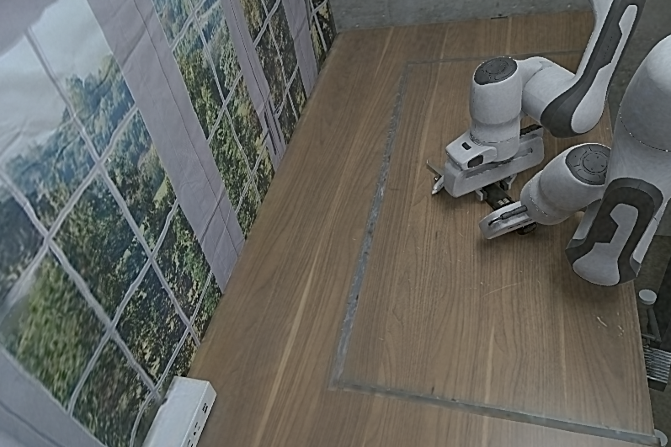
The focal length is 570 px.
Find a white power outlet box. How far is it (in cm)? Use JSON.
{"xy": [177, 439], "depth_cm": 92.2}
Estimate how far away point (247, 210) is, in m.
1.291
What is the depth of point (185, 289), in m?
1.033
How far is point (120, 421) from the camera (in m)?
0.892
